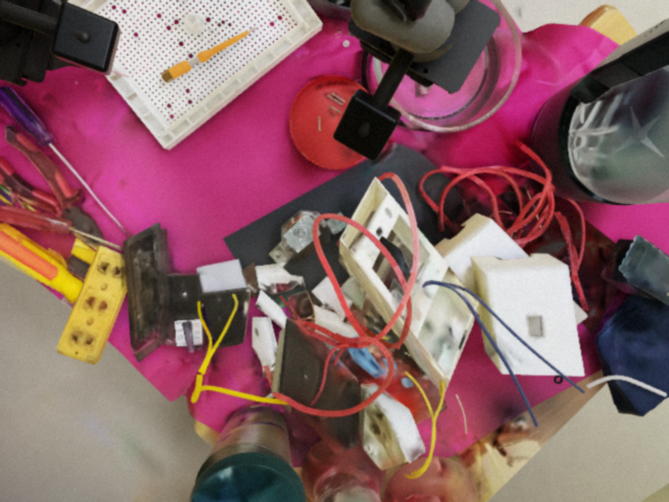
distance from camera to the cream open switch box at x=429, y=341 (mm) = 548
distance from camera to the surface at x=116, y=81 (mm) = 504
distance from camera to the white perforated plastic panel at x=194, y=24 (mm) = 492
